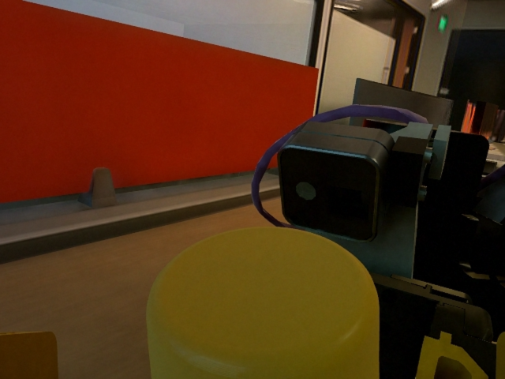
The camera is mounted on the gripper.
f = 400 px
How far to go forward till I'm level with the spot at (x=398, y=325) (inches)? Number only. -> 3.1
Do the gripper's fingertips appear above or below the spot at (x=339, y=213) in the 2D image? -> below
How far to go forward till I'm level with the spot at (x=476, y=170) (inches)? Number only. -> 6.2
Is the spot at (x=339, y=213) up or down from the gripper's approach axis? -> up
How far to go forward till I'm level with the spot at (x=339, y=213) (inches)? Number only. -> 3.3
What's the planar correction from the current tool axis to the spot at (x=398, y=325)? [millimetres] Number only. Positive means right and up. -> [56, -28]
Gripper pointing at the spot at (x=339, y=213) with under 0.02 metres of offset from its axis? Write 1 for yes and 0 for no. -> 0
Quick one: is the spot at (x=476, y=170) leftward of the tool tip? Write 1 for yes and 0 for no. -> 0
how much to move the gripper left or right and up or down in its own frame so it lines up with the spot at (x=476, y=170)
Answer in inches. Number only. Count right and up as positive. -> [5.1, 1.4]
